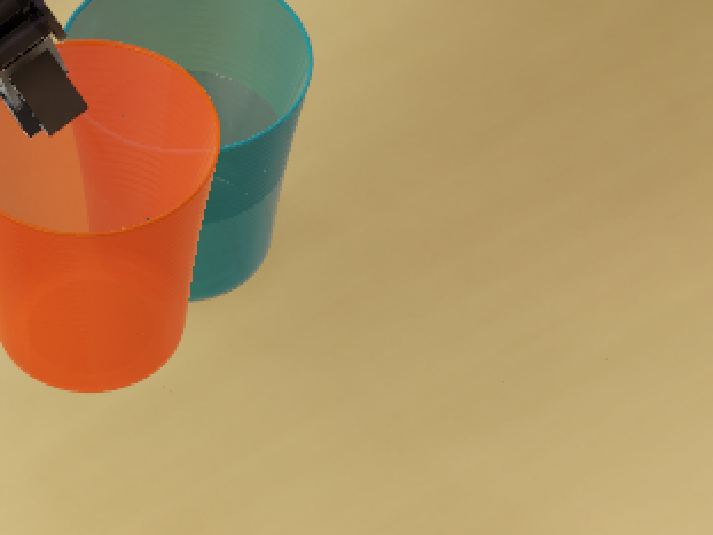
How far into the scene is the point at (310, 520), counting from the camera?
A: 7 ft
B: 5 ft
A
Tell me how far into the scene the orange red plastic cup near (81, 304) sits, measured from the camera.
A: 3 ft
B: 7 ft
B
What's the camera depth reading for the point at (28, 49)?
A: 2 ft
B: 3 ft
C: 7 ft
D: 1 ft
C
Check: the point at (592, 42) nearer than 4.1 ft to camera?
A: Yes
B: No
B
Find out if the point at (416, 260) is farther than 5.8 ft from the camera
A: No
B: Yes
B
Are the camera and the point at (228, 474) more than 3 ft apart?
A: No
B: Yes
B
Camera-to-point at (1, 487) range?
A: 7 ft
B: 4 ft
A
